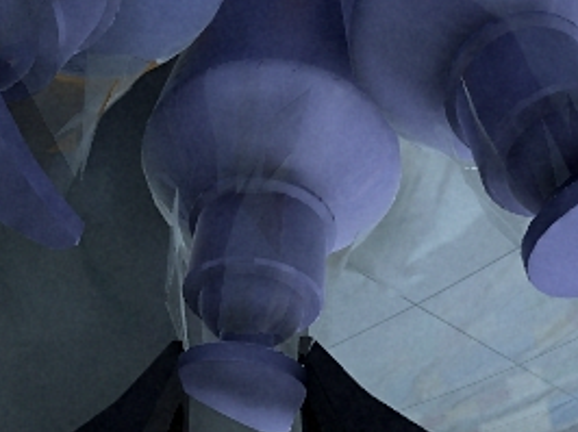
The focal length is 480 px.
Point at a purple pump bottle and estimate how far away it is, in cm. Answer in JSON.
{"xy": [244, 246], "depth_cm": 10.3}
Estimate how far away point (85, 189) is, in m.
0.166
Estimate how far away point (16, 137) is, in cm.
6.3
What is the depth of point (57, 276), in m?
0.143
